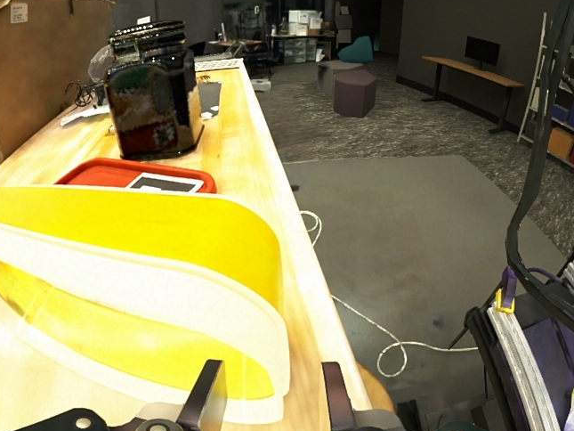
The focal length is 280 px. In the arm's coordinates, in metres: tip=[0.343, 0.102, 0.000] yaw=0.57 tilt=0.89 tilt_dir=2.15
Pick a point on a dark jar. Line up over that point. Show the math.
Dark jar: pixel (153, 127)
Going straight down, the gripper lands at: (276, 400)
Gap right in the picture ≈ -0.168 m
Gap up in the picture ≈ 0.280 m
Picture right, in the arm's axes = (cos(yaw), sin(yaw)) = (cos(0.57), sin(0.57)) = (0.842, 0.540)
Picture up, in the arm's axes = (-sin(yaw), cos(yaw)) = (-0.540, 0.842)
Move = gap right × picture right + gap up × picture up = -0.168 × (0.842, 0.540) + 0.280 × (-0.540, 0.842) = (-0.293, 0.145) m
Goal = tip + move = (0.343, 0.102) + (-0.293, 0.145) = (0.050, 0.247) m
Length of the move = √((-0.293)² + 0.145²) = 0.327 m
Lined up to begin with (within 0.02 m)? 0.327 ≥ 0.02, so no
